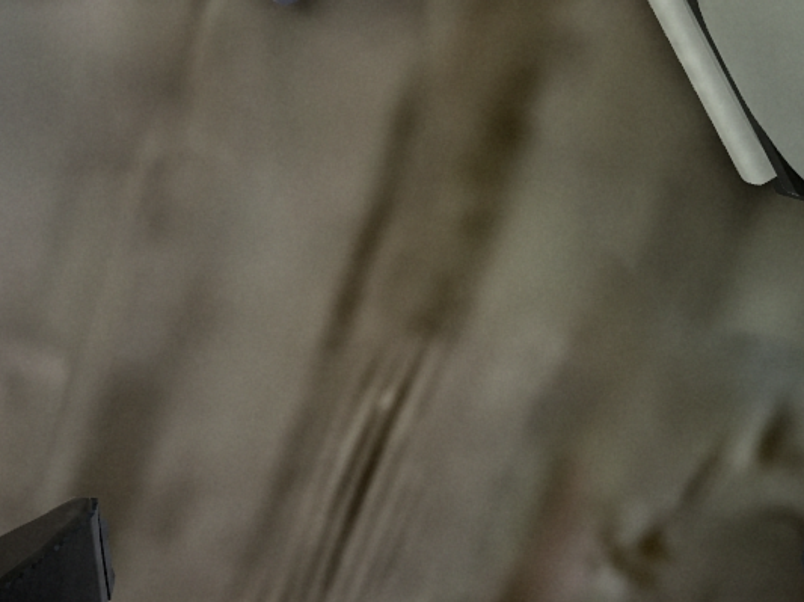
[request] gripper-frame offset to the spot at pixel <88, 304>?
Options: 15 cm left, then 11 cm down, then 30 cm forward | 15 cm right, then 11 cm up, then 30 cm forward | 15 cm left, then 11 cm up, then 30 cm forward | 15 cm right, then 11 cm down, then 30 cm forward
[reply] 15 cm left, then 11 cm down, then 30 cm forward
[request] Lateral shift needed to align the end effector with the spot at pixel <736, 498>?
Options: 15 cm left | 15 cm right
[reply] 15 cm right
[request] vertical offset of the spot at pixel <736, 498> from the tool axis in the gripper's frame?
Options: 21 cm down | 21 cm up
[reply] 21 cm down
